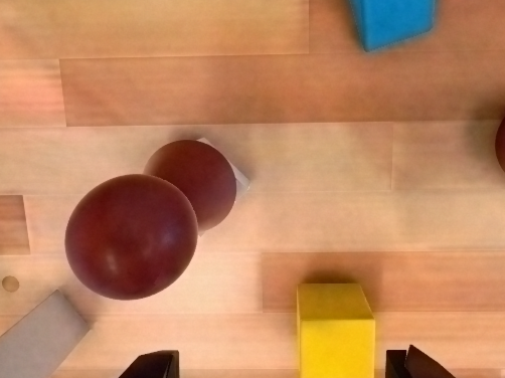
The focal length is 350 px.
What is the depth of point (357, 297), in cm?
15.3
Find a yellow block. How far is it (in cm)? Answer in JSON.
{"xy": [350, 346], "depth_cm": 13.9}
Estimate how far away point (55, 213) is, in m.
0.163
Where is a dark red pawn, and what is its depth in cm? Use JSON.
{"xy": [123, 250], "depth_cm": 7.5}
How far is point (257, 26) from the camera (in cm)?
14.9
